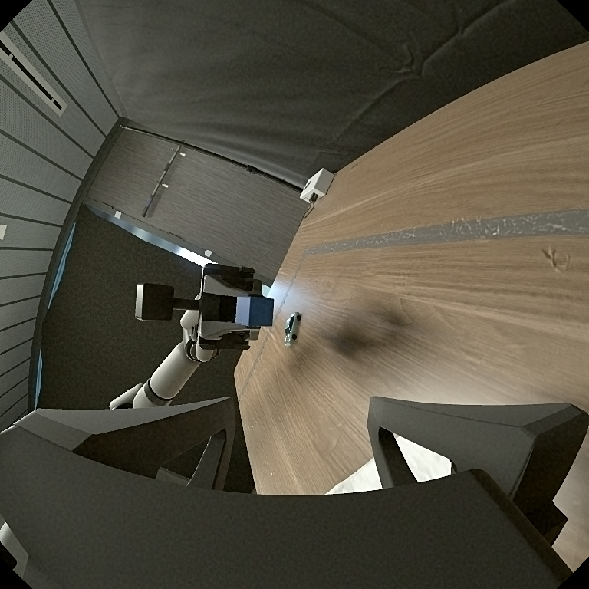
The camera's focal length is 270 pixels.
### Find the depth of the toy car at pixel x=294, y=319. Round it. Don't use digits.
fifty-four centimetres

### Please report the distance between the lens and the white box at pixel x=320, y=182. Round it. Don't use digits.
seventy-five centimetres

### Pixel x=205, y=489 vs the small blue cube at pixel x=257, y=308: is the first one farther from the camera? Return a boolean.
false

